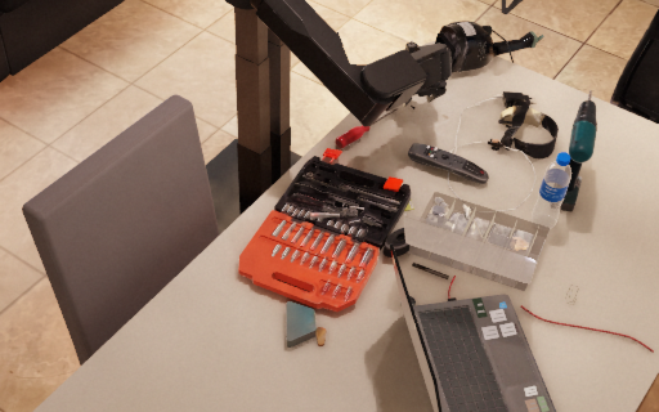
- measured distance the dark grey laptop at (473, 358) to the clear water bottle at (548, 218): 41 centimeters.
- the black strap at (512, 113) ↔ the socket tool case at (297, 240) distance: 67 centimeters.
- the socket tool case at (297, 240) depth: 211 centimeters.
